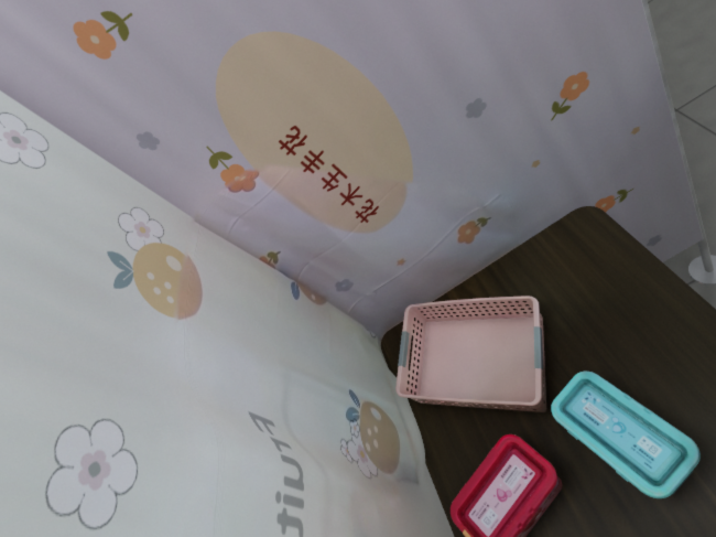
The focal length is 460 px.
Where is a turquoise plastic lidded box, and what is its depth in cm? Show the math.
Location: (584, 412)
Opposite edges: (604, 461), (644, 406)
Apparent span = sqrt((644 - 604)^2 + (461 - 406)^2) = 68 px
Actual span: about 10.3 cm
Distance from the camera = focal length * actual span / apparent span = 460 * 10.3 / 68 = 69.7 cm
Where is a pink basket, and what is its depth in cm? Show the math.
Location: (487, 346)
Opposite edges: (399, 353), (544, 353)
Apparent span = 544 - 399 = 145 px
Actual span: about 29.8 cm
Distance from the camera = focal length * actual span / apparent span = 460 * 29.8 / 145 = 94.5 cm
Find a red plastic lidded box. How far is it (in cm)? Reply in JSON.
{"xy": [488, 496], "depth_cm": 78.1}
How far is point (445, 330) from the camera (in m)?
1.095
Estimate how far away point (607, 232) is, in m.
0.976
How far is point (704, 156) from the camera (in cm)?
162.7
